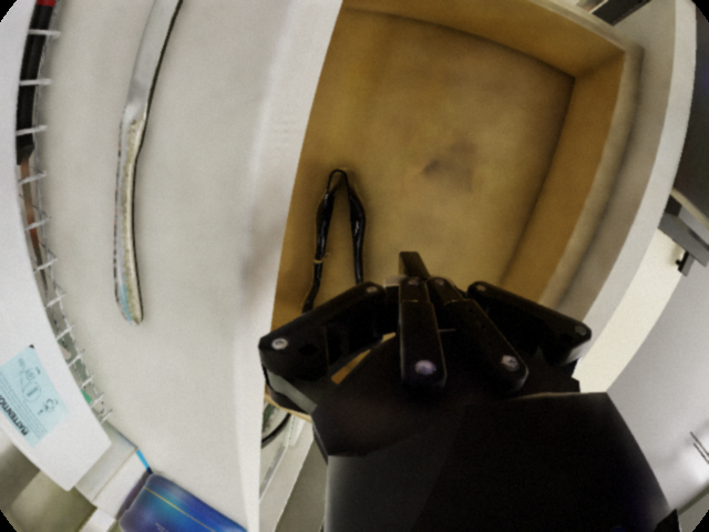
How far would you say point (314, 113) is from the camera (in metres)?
0.240

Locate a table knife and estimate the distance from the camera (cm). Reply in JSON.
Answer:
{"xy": [122, 253], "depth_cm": 11.8}

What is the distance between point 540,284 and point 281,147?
0.564 feet

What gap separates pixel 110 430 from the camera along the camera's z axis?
10.78 inches

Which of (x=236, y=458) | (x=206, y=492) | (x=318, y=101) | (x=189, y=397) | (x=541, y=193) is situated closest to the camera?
(x=189, y=397)

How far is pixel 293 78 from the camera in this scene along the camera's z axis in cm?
8.9

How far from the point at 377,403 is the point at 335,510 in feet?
0.102

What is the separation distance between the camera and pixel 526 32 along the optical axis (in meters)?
0.136

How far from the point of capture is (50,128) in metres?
0.111

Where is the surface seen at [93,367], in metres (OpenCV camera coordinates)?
(-0.270, 0.105, 0.210)

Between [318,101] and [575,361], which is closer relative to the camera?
[575,361]

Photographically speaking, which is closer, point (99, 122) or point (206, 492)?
point (99, 122)

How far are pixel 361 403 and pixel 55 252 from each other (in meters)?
0.265

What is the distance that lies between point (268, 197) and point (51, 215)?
20.3cm

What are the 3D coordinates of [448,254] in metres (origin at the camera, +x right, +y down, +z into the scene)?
(0.083, -0.010, 0.253)

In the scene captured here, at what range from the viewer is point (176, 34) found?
77mm

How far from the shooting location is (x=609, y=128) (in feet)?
0.369

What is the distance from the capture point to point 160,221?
111 millimetres
